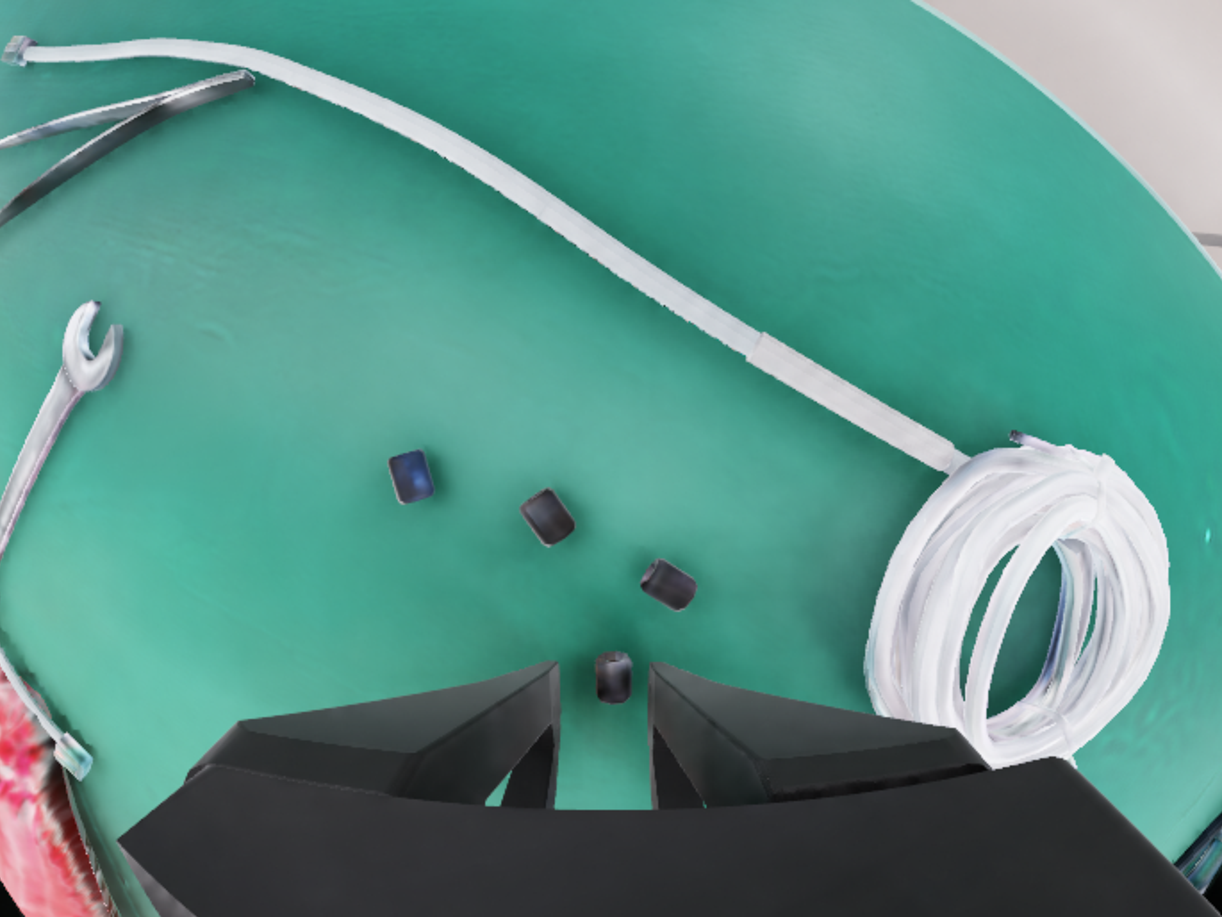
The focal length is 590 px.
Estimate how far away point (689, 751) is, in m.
0.063
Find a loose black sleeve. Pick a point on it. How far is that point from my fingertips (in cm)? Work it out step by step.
Where the fingertips would meet: at (603, 691), depth ≈ 11.3 cm
Loose black sleeve: at (614, 687), depth ≈ 11.0 cm
Forward = object depth - fingertip depth = 11.0 - 11.3 = -0.3 cm
Right of the fingertips ≈ 0.2 cm
Down from the fingertips ≈ -0.1 cm
Straight-line distance = √(forward² + right² + down²) = √((-0.3)² + 0.2² + (-0.1)²) = 0.4 cm
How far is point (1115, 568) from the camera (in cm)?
9.1
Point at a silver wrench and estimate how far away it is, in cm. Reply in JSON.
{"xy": [102, 368], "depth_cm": 9.8}
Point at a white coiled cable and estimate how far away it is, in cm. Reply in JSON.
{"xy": [1128, 553], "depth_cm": 8.5}
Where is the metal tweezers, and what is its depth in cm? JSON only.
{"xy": [143, 107], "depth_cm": 8.3}
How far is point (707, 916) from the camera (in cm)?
2.7
